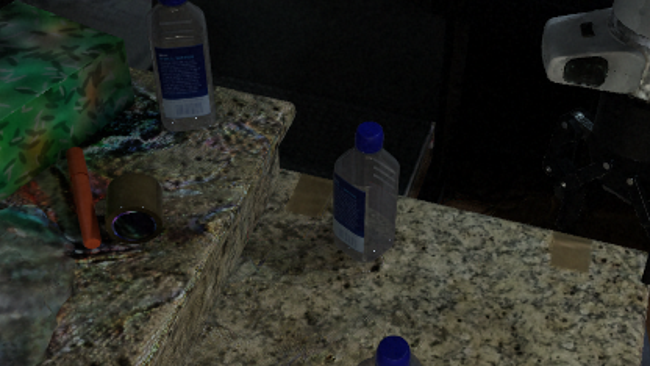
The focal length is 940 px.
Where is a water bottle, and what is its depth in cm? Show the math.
Location: (188, 72)
Opposite edges: (153, 69), (210, 60)
Apparent span = √((210 - 153)² + (69 - 60)²) = 58 px
Physical span ≈ 6.1 cm
Distance = focal length × physical span / apparent span = 940 × 6.1 / 58 = 98.9 cm
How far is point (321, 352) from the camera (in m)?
1.024
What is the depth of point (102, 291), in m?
0.907
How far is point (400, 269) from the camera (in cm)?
111.9
